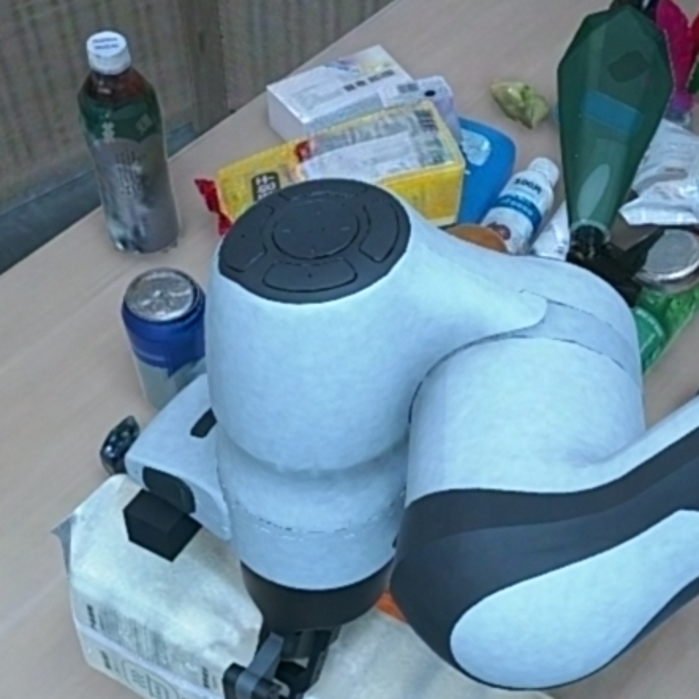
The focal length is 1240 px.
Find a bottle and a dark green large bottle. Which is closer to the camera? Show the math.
Bottle: pixel (132, 105), depth ~ 99.1 cm
Dark green large bottle: pixel (608, 94), depth ~ 112.1 cm
Depths: 99.1 < 112.1
Answer: bottle
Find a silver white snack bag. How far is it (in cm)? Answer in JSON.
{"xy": [672, 155], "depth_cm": 116.3}
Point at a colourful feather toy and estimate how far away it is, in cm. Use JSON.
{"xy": [682, 46], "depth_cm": 122.7}
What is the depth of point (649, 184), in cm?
113.3
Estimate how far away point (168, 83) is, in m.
2.116
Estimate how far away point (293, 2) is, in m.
2.014
